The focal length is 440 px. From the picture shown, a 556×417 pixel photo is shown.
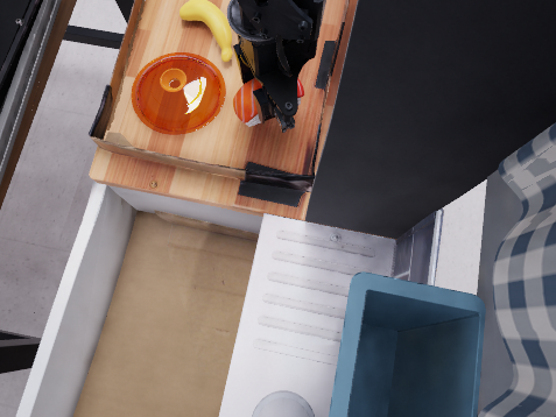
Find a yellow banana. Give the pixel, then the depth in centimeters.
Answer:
(223, 30), 40.8 centimeters

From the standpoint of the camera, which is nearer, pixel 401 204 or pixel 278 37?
pixel 278 37

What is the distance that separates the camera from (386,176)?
23.8 centimetres

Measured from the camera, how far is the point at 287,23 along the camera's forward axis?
0.779 feet

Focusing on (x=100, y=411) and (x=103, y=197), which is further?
(x=100, y=411)

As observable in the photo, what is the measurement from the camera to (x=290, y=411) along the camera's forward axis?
293 millimetres

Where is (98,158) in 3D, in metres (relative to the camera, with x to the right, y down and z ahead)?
(-0.161, -0.044, 0.392)

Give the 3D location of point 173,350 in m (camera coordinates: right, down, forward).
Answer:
(-0.107, 0.144, 0.445)

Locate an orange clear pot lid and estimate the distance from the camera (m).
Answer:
(159, 98), 0.390 m

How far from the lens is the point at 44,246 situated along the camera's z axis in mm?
910

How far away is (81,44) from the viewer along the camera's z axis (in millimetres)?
1035

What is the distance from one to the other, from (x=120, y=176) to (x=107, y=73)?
734 millimetres

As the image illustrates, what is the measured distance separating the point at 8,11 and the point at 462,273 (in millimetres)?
851

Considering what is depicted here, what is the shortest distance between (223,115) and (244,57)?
91mm

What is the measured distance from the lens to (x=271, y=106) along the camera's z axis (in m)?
0.314

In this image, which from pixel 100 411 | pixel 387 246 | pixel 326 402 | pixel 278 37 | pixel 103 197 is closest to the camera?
pixel 278 37

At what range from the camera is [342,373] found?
17.8cm

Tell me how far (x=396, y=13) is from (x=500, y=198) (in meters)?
0.107

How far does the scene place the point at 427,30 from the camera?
0.413 feet
